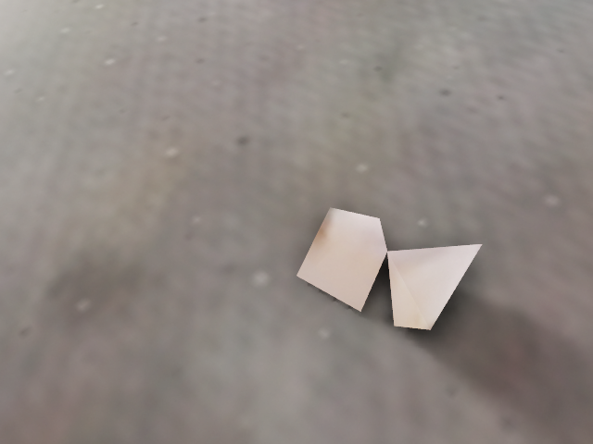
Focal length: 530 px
Camera distance of the surface at x=407, y=153? Answer: 25 cm
From this vantage point, how far off is the surface at x=225, y=210? Answer: 24 cm
More than 12 cm between the camera and the surface at x=459, y=90? True or false? Answer: True
Out of the surface at x=134, y=436 and the surface at x=402, y=198, which one is the farther away? Answer: The surface at x=402, y=198
Is the camera more than 70 cm away from the surface at x=107, y=15? True or false? Answer: False
From where this photo was taken, how far away is the surface at x=566, y=307? Answer: 20 cm
